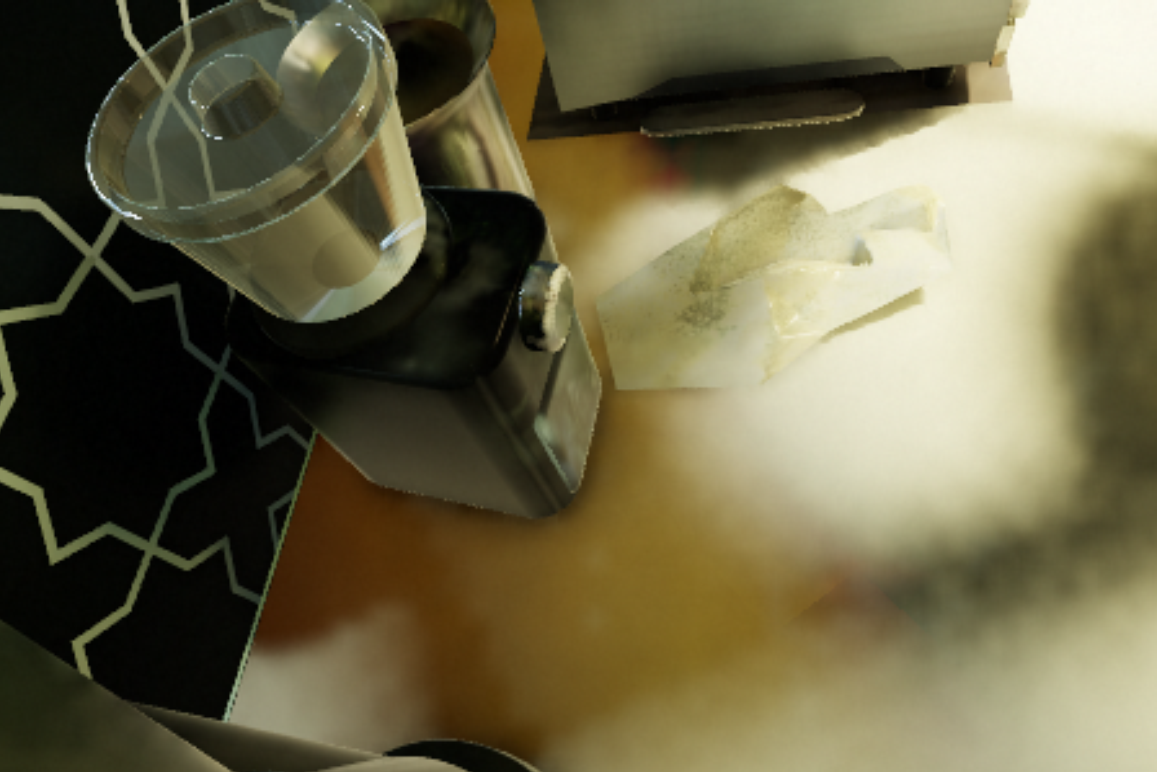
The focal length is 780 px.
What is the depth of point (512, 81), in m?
0.674
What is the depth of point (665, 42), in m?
0.536
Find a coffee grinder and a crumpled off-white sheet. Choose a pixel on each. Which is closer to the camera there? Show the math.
Coffee grinder: at (375, 290), depth ≈ 33.7 cm
Crumpled off-white sheet: at (706, 311), depth ≈ 49.6 cm
Depths: 33.7 < 49.6
Closer to the camera: coffee grinder
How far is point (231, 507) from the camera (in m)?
0.464
